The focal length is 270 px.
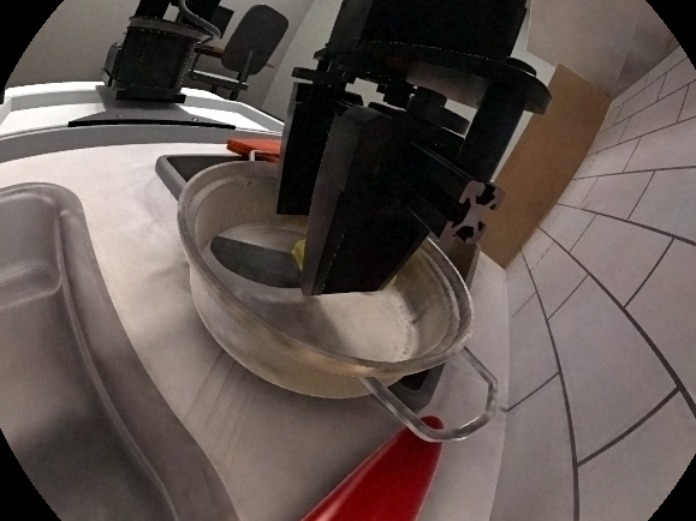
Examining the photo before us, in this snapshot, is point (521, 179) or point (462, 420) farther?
point (521, 179)

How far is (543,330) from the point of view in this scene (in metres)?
0.12

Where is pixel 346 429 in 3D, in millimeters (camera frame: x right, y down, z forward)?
(-1, 48, 67)

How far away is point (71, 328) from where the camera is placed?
0.07m

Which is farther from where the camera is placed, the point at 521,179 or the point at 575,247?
the point at 521,179

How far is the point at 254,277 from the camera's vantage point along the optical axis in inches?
2.98

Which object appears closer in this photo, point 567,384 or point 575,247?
point 567,384

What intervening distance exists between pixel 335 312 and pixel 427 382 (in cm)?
4.1

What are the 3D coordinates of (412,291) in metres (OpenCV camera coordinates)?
(0.028, 0.013, 0.114)

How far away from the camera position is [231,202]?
9.3 cm

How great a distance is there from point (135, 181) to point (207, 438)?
0.13 meters

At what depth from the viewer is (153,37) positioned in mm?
147

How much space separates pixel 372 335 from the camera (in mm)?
91

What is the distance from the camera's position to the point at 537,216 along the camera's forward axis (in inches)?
10.43

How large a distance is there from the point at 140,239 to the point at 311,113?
82 mm

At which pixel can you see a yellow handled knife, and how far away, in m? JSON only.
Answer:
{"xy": [281, 275], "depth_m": 0.083}

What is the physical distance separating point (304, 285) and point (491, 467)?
0.312 ft

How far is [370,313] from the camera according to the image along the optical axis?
0.331ft
